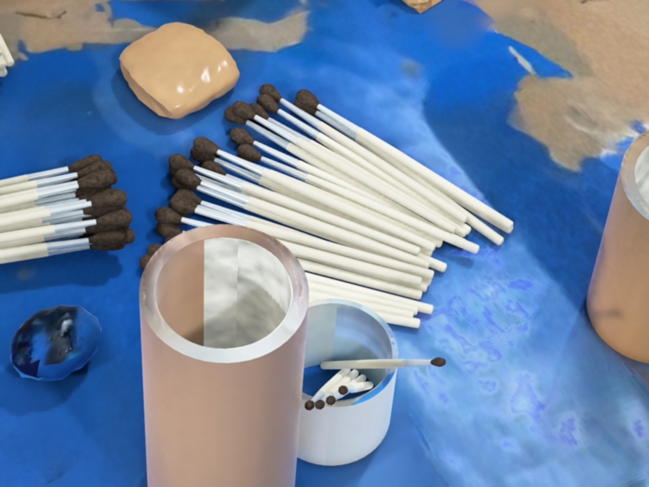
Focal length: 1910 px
> If you stretched a string from the brush at (173, 160) straight to point (554, 12), how long would it be?
[A] 0.16 meters
[B] 0.34 meters
[C] 0.08 meters
[B] 0.34 meters
> What's the range from the camera to the brush at (173, 160)?
[A] 1.38 meters
[B] 0.64 meters
[C] 2.99 meters
[A] 1.38 meters
> Next: point (583, 77) or point (81, 405), which is closer to the camera?
[A] point (583, 77)
[B] point (81, 405)
[B] point (81, 405)
> Tell which is farther away: point (247, 456) or point (554, 12).
[A] point (247, 456)
[B] point (554, 12)
[B] point (554, 12)
> What's the distance from my viewpoint to point (151, 117)?
[A] 1.43 meters
[B] 3.22 meters
[C] 4.82 meters
[D] 2.15 meters
[A] 1.43 meters
> Distance from camera to point (507, 409): does it exceed 2 meters?
[A] Yes
[B] No
[B] No
> What's the range from the camera to point (422, 438)?
[A] 2.06 meters
[B] 3.34 meters
[C] 1.27 meters
[C] 1.27 meters
